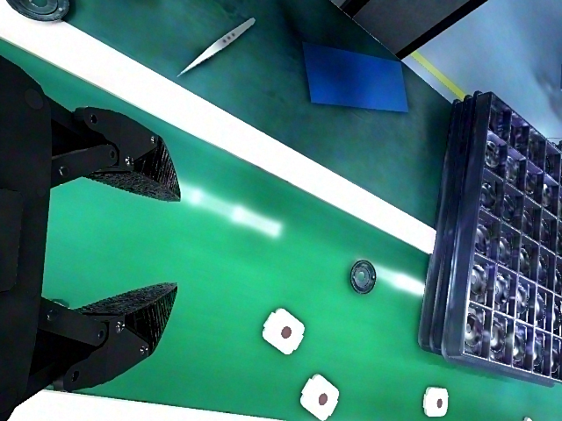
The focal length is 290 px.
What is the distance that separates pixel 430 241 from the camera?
45.7 centimetres

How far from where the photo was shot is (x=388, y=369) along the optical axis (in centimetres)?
39.6

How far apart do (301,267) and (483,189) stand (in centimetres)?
34.0

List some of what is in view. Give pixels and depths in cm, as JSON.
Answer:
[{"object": "blue rectangular sheet", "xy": [386, 91], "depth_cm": 44.5}, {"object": "white conveyor rail", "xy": [140, 85], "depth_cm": 28.4}, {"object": "silver metal tweezers", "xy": [218, 46], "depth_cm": 32.2}]

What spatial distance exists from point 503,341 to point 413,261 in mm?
179

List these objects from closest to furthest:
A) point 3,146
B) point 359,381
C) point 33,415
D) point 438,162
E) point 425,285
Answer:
point 3,146, point 33,415, point 359,381, point 425,285, point 438,162

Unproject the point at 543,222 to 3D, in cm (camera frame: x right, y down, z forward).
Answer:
(48.7, 2.2, 53.1)

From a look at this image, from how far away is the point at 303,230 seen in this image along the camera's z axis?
0.357m

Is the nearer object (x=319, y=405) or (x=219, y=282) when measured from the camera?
(x=219, y=282)

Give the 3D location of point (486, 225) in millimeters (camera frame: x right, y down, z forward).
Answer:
(329, 25, 458)

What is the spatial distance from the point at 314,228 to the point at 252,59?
0.724 feet

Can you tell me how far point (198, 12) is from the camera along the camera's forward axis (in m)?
0.321

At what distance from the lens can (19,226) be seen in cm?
6.2

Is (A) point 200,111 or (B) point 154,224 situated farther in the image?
(A) point 200,111

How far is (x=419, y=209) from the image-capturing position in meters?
0.455

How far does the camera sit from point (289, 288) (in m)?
0.340

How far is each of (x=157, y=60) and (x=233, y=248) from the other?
211 mm

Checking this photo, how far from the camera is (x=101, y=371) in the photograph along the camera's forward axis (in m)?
0.108
